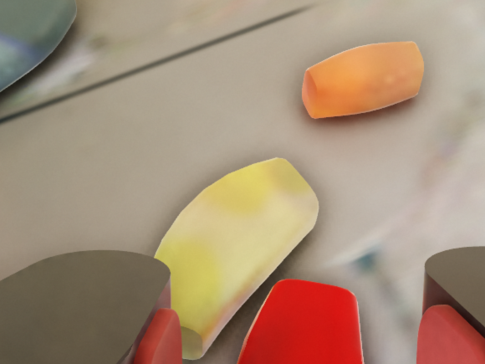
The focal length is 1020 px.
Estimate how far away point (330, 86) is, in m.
0.25
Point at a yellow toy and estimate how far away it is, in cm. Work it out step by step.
Location: (244, 233)
Edges: (180, 212), (262, 282)
Apparent size = √((262 − 180)² + (282 − 212)²) = 108 px
True size ≈ 2.3 cm
Distance from the camera = focal length × true size / apparent size = 1020 × 2.3 / 108 = 21.7 cm
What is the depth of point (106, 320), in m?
0.15
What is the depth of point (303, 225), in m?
0.22
